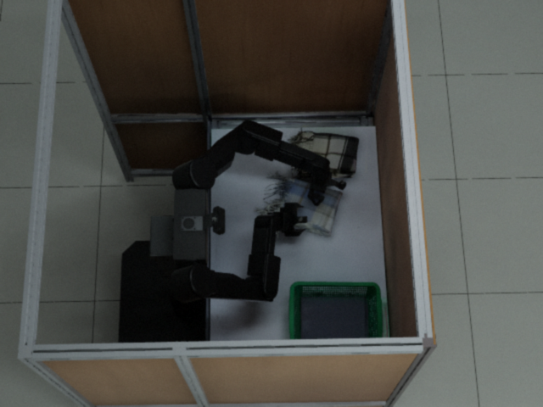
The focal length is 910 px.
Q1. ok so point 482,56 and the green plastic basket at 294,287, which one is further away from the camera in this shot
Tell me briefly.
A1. Point 482,56 lies farther out.

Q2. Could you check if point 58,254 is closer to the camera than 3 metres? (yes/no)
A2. no

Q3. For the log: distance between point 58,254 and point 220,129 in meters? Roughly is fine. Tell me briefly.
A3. The distance is about 1.2 metres.

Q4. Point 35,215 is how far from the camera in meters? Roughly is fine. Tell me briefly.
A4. It's about 2.8 metres away.

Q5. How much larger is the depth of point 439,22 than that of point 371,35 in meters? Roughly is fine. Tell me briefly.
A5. Around 1.5 metres deeper.

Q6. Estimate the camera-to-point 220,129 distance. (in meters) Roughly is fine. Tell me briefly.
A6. Roughly 3.9 metres.

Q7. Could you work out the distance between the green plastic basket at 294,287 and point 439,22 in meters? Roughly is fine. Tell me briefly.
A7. 2.1 metres or so.

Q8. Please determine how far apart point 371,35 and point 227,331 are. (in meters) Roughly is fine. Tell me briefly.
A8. Around 1.3 metres.

